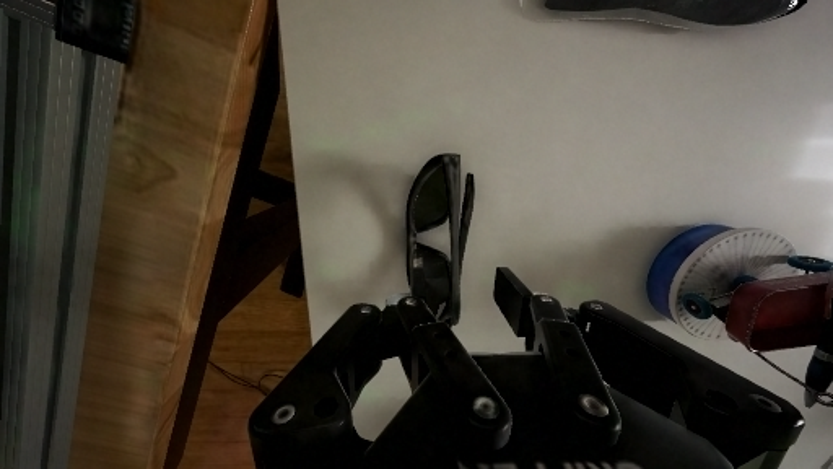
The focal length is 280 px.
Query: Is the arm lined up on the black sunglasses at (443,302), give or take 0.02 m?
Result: No.
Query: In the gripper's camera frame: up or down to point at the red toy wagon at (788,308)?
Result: Down.
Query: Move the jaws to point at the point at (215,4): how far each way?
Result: Left 0.150 m and up 0.163 m.
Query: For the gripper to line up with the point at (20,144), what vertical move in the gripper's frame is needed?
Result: Up 0.078 m.
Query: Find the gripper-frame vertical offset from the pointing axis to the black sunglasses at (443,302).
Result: Down 0.049 m.
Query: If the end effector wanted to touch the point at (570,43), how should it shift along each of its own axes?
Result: Right 0.090 m, up 0.150 m and forward 0.080 m.
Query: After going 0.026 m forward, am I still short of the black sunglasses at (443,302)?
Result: Yes.
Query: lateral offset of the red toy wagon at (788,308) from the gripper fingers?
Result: Right 0.254 m.
